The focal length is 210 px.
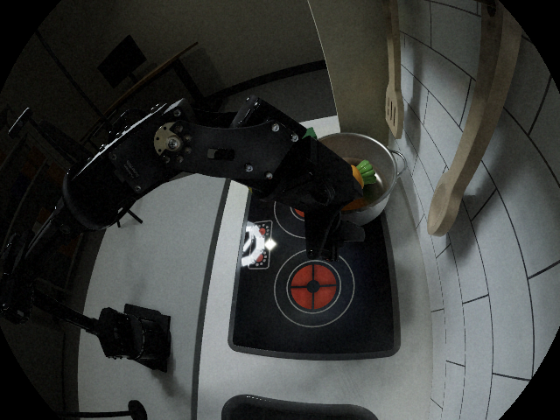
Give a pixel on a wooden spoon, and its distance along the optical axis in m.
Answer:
(489, 106), 0.041 m

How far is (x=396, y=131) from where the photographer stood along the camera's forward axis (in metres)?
0.169

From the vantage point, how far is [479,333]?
7.0 cm

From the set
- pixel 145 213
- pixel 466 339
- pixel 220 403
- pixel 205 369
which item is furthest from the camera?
pixel 145 213

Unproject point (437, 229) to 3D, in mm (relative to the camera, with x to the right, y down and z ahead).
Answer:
(95, 12, 101)

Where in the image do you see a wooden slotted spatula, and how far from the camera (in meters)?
(391, 20), 0.092 meters

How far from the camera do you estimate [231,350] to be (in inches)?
8.06

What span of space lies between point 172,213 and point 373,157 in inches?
21.14

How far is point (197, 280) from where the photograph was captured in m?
0.408

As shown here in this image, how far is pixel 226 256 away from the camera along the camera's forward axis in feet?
0.910

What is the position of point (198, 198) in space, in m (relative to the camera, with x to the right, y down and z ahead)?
(-0.226, -0.033, 0.547)

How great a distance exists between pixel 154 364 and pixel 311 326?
0.404 m

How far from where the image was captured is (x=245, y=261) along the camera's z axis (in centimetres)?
26.0

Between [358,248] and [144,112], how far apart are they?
0.232 meters

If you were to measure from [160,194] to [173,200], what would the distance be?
98mm

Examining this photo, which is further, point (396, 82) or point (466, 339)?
point (396, 82)

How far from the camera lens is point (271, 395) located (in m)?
0.163

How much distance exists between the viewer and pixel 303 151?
0.117 meters
